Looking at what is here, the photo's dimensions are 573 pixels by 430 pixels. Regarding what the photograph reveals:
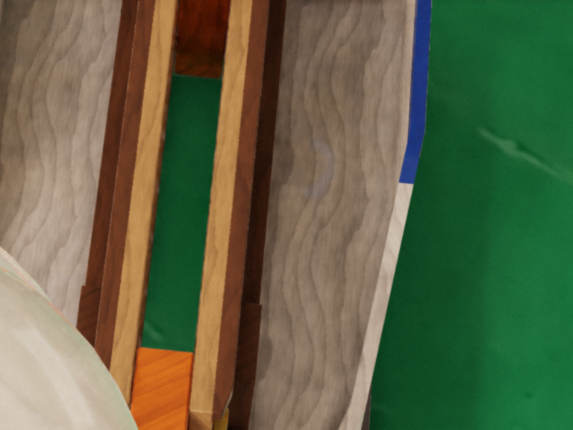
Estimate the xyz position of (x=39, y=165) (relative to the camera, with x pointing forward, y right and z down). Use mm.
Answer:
(822, -69, -14)

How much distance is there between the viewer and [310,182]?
2.713ft

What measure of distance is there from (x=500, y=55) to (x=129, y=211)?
23.9cm

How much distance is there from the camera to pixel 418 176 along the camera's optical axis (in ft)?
3.02

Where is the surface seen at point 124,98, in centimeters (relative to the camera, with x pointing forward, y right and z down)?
(81.6, -4.5, -3.2)

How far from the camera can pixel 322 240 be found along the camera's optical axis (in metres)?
0.82

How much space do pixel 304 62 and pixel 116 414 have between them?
555 millimetres

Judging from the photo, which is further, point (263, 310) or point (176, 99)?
point (176, 99)

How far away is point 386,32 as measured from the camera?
2.820 ft

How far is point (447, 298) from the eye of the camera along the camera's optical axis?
0.89 metres

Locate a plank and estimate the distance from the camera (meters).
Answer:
[246,83], 0.767 meters

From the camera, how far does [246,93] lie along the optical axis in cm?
76.5

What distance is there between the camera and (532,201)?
91.7 cm

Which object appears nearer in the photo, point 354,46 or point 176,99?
point 354,46

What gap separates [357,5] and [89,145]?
0.09 metres

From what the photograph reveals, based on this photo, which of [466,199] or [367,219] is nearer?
[367,219]

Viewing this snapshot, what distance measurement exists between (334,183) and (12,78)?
0.10 m

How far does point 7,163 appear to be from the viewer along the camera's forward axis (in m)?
0.82
